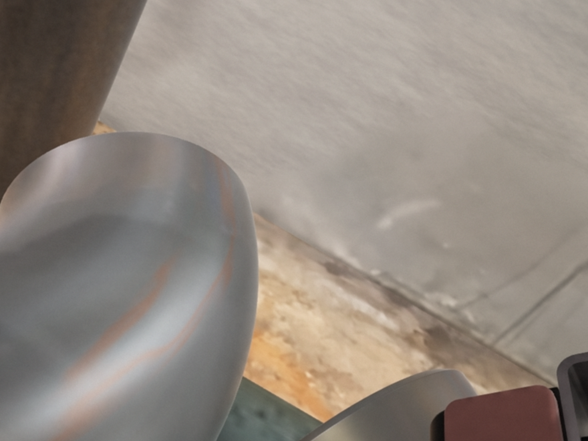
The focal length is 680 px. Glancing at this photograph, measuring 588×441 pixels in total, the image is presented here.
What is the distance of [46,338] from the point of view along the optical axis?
0.18 m

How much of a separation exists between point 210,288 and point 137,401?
0.05 meters

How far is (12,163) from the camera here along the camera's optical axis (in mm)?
627

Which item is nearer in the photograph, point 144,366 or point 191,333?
point 144,366

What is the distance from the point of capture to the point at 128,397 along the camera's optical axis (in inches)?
7.42

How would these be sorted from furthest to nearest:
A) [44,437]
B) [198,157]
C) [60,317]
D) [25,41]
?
[25,41] → [198,157] → [60,317] → [44,437]

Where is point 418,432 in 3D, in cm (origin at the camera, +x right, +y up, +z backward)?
(4.1, -7.0, -22.7)

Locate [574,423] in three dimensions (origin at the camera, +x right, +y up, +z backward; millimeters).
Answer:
(48, -35, -118)

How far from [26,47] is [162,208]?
0.38 metres

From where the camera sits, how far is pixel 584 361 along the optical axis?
0.412ft

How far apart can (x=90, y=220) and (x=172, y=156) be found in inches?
2.07

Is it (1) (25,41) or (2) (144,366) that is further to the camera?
(1) (25,41)

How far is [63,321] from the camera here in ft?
0.61

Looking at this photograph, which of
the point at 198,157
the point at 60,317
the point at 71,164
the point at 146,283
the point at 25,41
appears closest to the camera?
the point at 60,317

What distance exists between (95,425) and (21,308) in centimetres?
3.7

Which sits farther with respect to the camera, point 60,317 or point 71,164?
point 71,164

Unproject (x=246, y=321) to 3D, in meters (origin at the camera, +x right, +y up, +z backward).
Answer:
(-0.017, -0.037, -0.255)

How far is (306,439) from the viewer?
0.762 ft

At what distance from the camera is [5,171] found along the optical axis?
0.63m

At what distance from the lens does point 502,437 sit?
119mm

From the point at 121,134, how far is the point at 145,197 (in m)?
0.04

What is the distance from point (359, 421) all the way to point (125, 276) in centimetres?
9.0

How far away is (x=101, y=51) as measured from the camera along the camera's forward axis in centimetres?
58.4
